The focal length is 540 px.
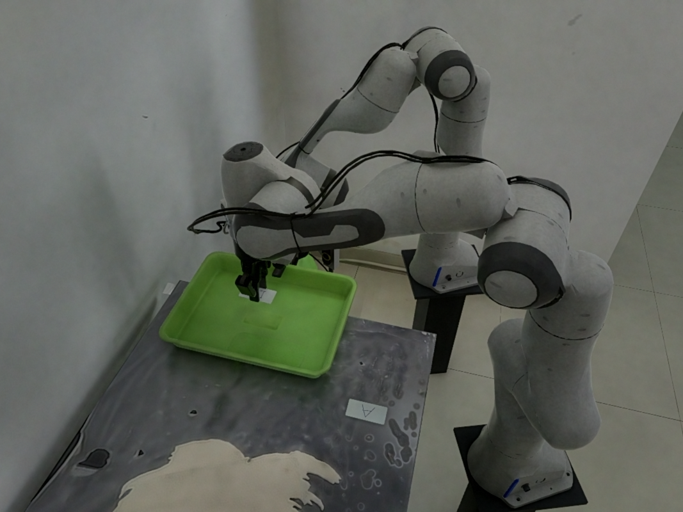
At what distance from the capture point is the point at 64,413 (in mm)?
999

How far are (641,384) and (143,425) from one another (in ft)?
5.580

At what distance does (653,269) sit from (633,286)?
15.9cm

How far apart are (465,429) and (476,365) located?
726 mm

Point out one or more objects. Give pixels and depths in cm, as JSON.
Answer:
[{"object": "white paper card", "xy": [374, 411], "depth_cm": 102.2}]

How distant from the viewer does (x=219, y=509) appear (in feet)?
2.919

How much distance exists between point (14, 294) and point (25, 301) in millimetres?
30

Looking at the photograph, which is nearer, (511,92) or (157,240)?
(157,240)

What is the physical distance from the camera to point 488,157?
1828 mm

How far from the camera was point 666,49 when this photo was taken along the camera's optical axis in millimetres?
1476

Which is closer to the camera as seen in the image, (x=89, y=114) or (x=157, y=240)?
(x=89, y=114)

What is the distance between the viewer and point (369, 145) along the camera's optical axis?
6.285 ft

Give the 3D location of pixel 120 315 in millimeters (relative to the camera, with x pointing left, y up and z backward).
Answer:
(461, -125, -1125)

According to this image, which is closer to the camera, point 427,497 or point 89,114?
point 89,114

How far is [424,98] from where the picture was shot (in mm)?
1745

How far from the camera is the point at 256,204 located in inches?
33.50

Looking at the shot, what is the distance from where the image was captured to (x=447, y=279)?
1570 millimetres

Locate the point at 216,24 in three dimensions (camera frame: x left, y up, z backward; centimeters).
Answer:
(30.1, 55.7, -129.8)
